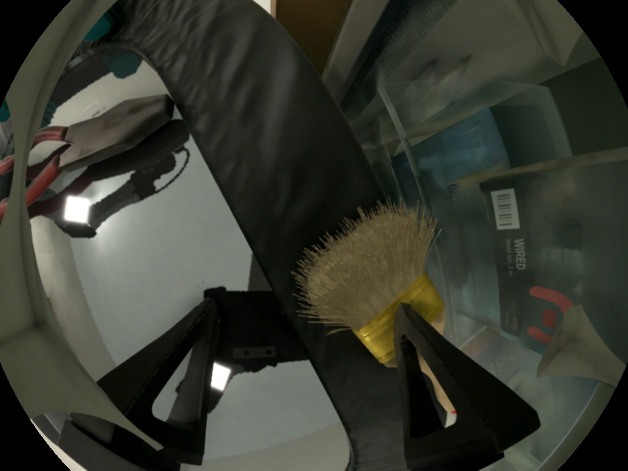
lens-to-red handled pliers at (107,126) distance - 7.6 centimetres
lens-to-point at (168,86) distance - 9.2 centimetres
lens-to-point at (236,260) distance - 10.9 centimetres
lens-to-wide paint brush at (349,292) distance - 9.5 centimetres
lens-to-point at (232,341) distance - 11.0 centimetres
